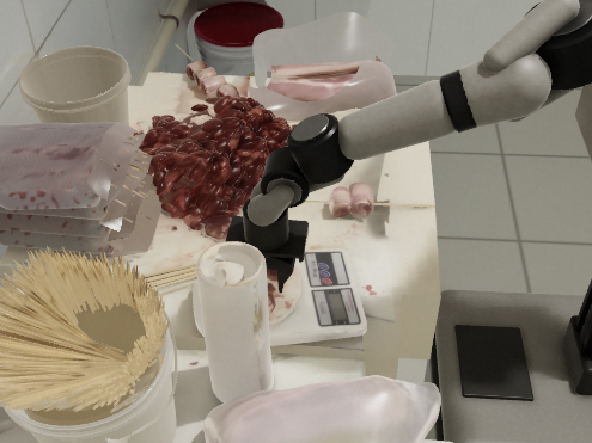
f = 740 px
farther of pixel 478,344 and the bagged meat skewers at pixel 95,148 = pixel 478,344
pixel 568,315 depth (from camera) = 5.8 ft
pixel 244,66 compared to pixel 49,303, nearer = pixel 49,303
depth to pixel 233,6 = 8.8 ft
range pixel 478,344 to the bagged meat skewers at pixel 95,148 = 3.4 ft
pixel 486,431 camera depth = 5.1 ft
